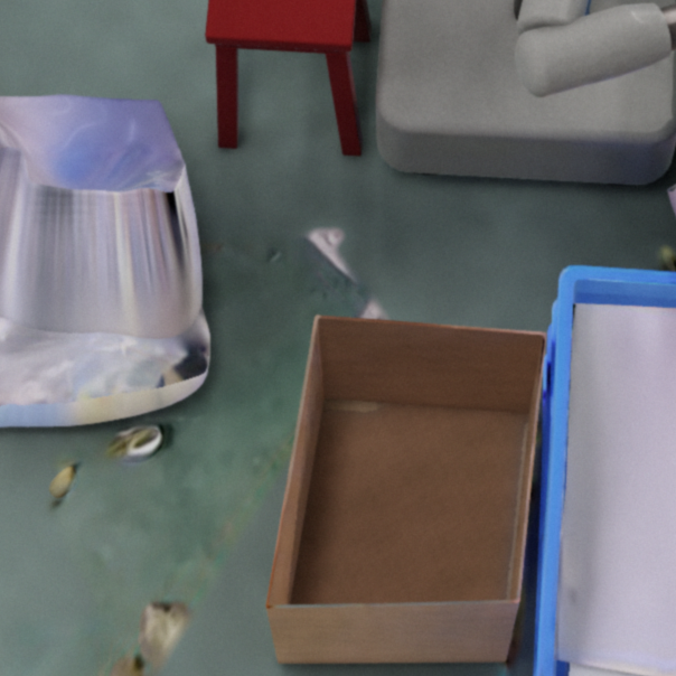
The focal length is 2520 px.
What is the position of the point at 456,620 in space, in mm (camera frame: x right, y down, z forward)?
(183, 438, 3910)

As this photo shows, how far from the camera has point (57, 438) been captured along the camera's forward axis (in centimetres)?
435.9

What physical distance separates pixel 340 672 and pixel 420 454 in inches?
15.66

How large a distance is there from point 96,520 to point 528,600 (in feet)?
2.45

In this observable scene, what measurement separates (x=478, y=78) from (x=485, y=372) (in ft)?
1.67

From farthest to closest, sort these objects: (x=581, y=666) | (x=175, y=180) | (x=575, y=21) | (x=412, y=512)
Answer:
1. (x=412, y=512)
2. (x=175, y=180)
3. (x=581, y=666)
4. (x=575, y=21)

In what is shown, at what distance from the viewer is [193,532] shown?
14.109 ft

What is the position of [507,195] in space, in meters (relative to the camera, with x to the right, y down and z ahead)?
(0.301, -0.253, 4.479)

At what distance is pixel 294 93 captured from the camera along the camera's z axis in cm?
455.1

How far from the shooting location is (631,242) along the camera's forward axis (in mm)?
4445

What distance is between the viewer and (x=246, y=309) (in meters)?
4.42

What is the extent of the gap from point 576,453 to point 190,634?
0.83 meters

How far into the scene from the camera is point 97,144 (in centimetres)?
417.3

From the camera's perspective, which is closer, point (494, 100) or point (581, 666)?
point (581, 666)

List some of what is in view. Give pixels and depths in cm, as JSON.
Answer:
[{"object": "big plastic bag", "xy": [87, 182], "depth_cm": 414.5}, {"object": "cardboard box", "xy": [367, 520], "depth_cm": 429.3}]

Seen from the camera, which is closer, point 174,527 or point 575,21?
point 575,21

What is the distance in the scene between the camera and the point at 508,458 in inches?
170.13

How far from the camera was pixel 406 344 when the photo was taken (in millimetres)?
4045
